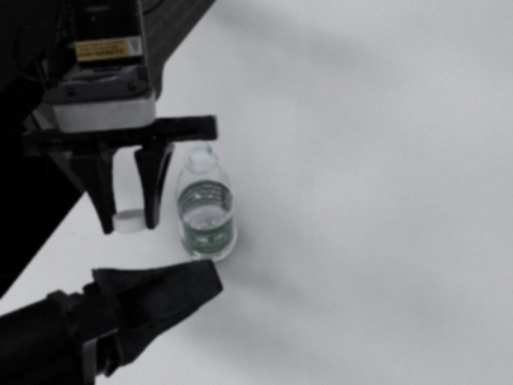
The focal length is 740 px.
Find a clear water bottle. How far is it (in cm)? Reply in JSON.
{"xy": [204, 183], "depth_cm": 70.7}
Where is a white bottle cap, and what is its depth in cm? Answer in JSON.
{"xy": [120, 223], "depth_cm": 62.7}
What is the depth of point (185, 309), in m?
0.436
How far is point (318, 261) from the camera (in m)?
0.822
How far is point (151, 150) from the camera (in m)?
0.611
